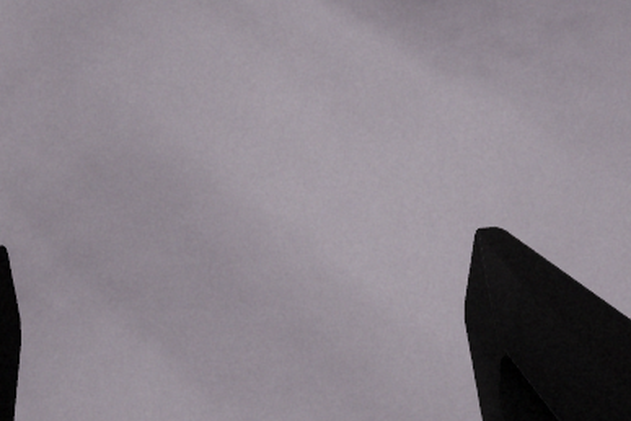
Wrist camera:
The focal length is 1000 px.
How deep is the surface at column 589, row 53 relative to the fingertips, in the gripper's pointing direction?
Approx. 15 cm.
The surface at column 589, row 53 is on the left or the right of the end effector?
Hmm, right.
